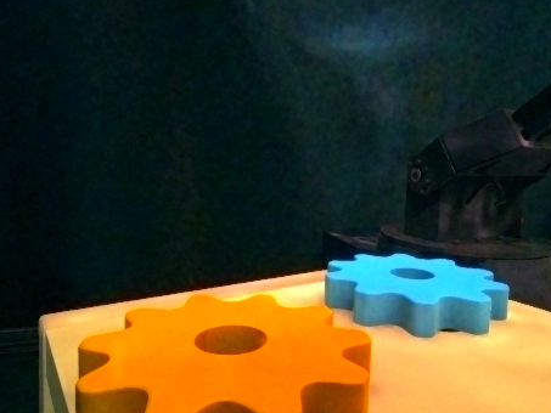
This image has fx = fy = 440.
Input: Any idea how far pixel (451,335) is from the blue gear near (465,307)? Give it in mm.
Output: 8 mm.
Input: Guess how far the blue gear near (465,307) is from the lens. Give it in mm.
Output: 111 mm.
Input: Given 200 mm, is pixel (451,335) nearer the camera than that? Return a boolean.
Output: True
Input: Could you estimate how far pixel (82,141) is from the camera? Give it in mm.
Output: 388 mm.
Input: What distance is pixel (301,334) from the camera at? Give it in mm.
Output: 87 mm.
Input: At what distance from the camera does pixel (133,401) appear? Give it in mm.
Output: 68 mm.
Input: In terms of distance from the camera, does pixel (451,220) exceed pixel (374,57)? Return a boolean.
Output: False
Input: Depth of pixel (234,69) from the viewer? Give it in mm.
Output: 432 mm.
